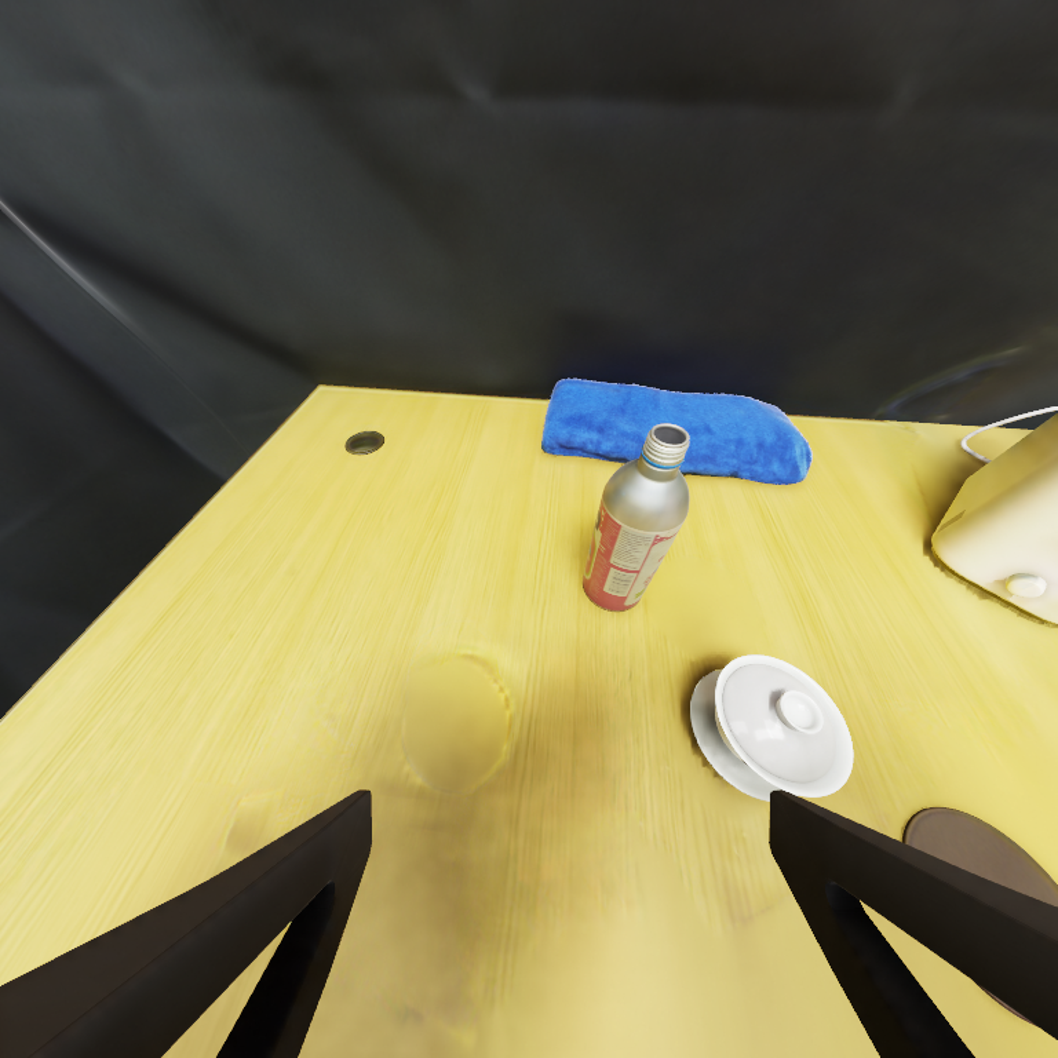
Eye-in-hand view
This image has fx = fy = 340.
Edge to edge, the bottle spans 2.4 inches.
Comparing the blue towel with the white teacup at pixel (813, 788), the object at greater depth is the blue towel.
